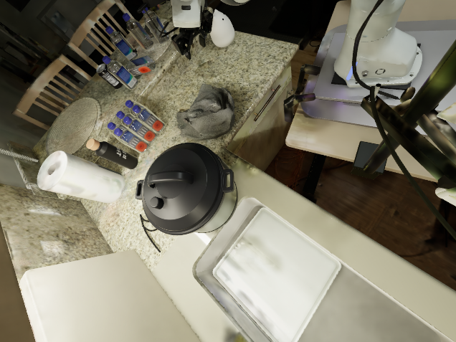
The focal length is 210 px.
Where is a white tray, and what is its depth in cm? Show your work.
Location: (273, 285)
Opposite edges: (248, 315), (305, 236)
Size in the image = √((305 - 248)² + (315 - 236)²) = 97 px
True size ≈ 34.9 cm
Depth = focal length × true size / size in the image = 210 × 34.9 / 97 = 75.6 cm
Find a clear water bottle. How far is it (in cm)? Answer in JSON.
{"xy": [141, 39], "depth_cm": 103.4}
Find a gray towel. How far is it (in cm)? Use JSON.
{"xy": [214, 107], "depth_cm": 81.7}
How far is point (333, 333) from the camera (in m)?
0.680
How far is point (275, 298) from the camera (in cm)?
73.1
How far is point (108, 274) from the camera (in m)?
0.649
